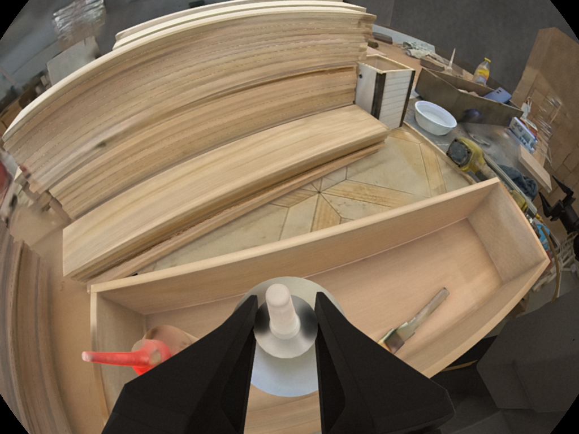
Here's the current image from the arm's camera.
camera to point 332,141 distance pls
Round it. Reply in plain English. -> About 0.34 m.
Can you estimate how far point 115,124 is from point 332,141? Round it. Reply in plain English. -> Just about 0.31 m.
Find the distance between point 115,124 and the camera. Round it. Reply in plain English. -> Somewhere near 0.22 m.
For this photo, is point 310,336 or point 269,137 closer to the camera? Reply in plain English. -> That's point 310,336.
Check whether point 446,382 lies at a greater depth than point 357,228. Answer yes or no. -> Yes
